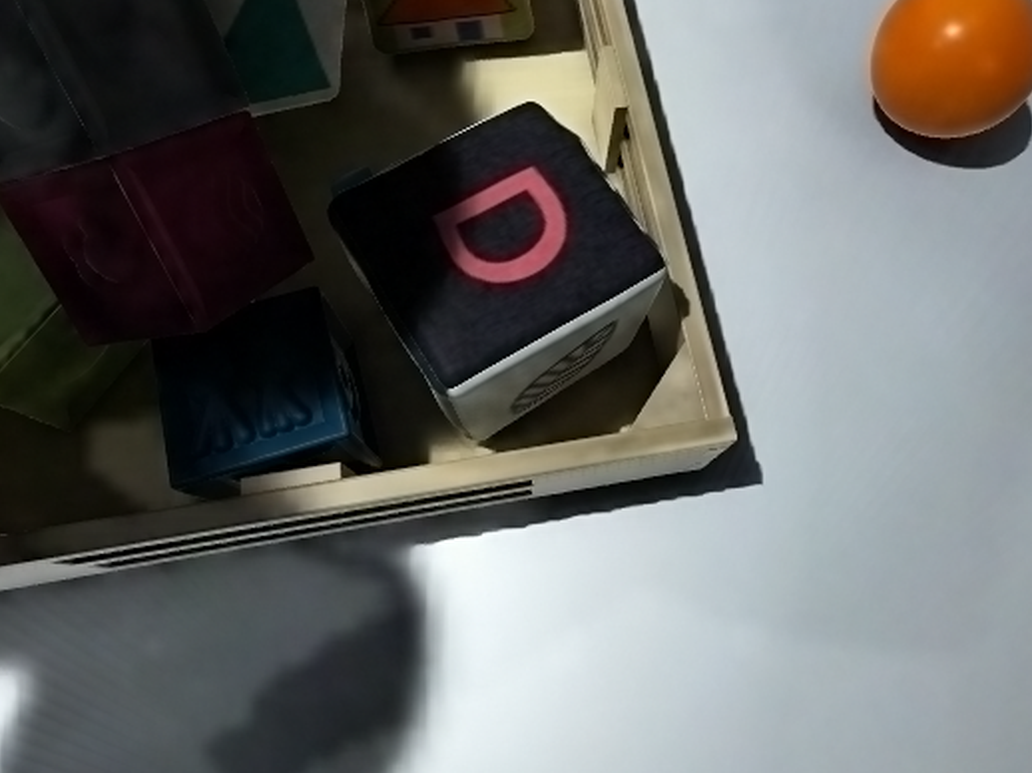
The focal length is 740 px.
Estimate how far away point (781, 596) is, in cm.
27.5
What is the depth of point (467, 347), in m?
0.214
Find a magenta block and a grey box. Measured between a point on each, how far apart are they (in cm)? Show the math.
Magenta block: at (132, 254), depth: about 21.2 cm
Grey box: at (28, 106), depth: about 19.6 cm
Gap in the image plane: about 4.2 cm
Depth gap = 21.2 - 19.6 = 1.6 cm
Straight-line distance = sqrt(gap in the image plane^2 + depth gap^2) = sqrt(4.2^2 + 1.6^2) = 4.5 cm
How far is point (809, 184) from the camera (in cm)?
34.3
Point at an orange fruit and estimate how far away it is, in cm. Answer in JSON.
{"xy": [945, 22], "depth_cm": 30.2}
